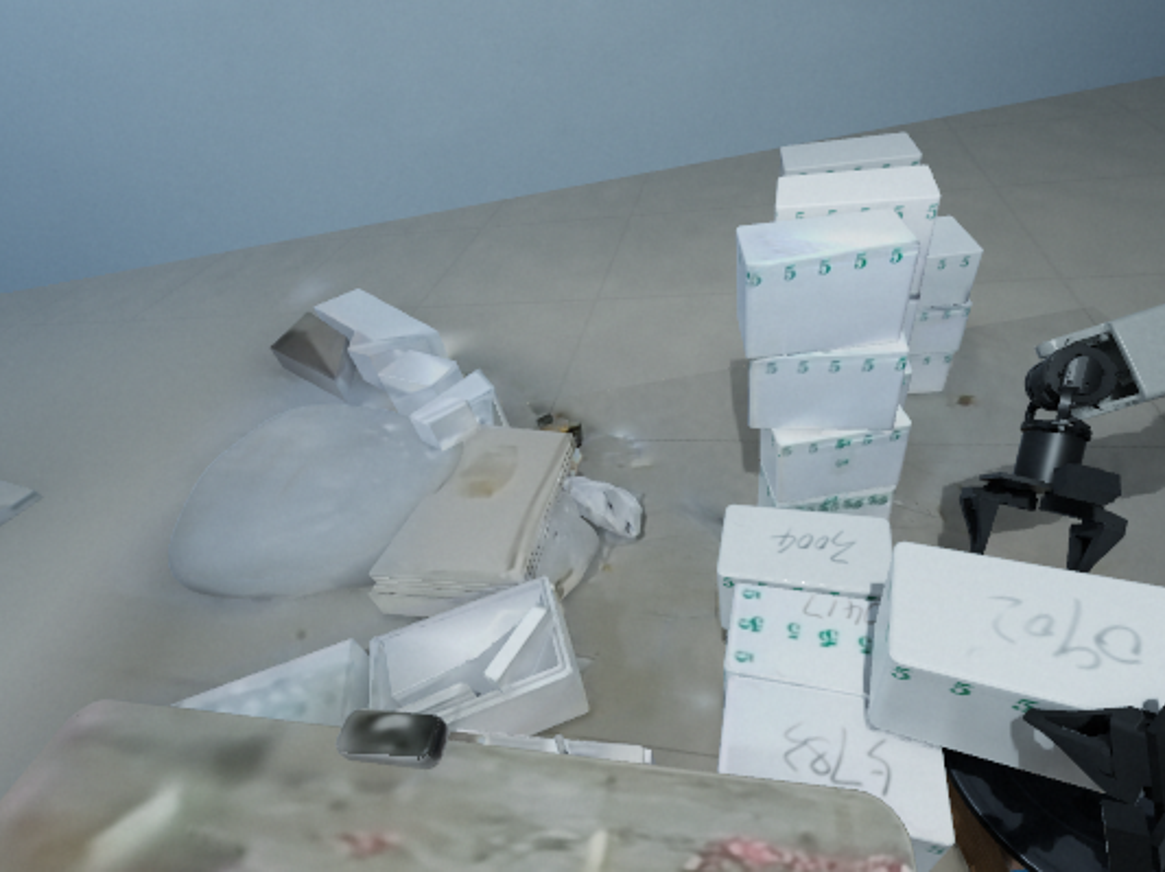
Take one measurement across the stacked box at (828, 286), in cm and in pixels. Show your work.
True size ≈ 21.4 cm
Edges: (820, 216), (836, 349)
Size in pixels = sqrt((836 - 820)^2 + (349 - 216)^2) = 134 px
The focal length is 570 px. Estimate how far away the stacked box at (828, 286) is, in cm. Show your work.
Depth = focal length * true size / size in pixels = 570 * 21.4 / 134 = 91.0 cm
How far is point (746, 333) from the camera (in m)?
0.940
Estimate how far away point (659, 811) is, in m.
0.560
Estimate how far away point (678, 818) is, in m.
0.554
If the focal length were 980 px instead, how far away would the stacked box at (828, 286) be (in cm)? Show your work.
Depth = focal length * true size / size in pixels = 980 * 21.4 / 134 = 156.5 cm
